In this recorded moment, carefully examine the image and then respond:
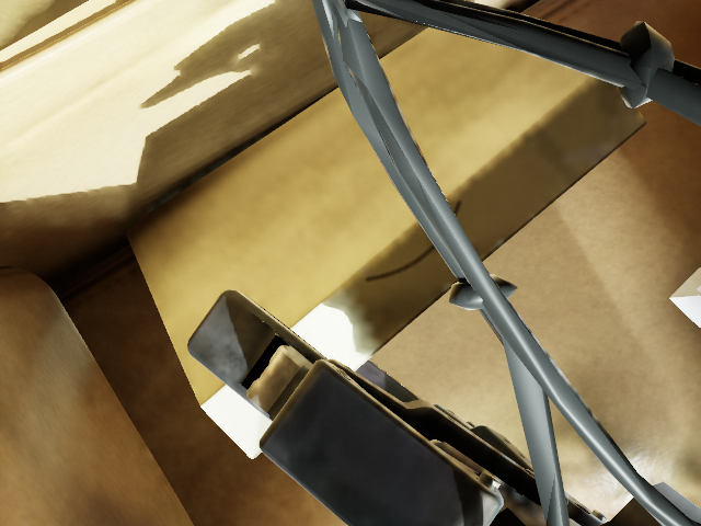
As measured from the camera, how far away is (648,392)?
23.06 inches

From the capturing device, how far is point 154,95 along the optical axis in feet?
1.50

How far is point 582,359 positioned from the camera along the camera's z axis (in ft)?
1.94

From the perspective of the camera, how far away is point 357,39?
0.783ft

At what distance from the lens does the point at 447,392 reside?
0.60 meters

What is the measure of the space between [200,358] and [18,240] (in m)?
0.16

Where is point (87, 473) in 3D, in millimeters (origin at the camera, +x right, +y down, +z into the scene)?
(-88, 71, 491)

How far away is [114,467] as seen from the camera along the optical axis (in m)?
0.52

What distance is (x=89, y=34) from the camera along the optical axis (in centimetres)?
35.9

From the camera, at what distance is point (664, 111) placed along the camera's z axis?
1.997 feet

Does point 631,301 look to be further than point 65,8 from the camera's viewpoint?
Yes

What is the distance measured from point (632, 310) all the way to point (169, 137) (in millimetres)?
202

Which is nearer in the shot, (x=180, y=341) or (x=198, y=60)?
(x=198, y=60)

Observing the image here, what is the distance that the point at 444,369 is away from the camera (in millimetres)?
602

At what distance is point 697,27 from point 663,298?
0.12 m

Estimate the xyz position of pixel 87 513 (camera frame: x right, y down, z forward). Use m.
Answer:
(-0.085, 0.080, 0.469)

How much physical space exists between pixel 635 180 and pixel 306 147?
0.14 meters

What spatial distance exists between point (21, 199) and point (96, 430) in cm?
9.4

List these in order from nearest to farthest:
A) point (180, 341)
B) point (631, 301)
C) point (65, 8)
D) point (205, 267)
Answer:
1. point (65, 8)
2. point (180, 341)
3. point (205, 267)
4. point (631, 301)

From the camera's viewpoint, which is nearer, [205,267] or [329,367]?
[329,367]

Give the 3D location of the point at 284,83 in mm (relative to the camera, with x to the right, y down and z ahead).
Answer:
(-25, -67, 544)

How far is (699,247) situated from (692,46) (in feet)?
0.29

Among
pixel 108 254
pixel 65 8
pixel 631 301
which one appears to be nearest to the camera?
pixel 65 8
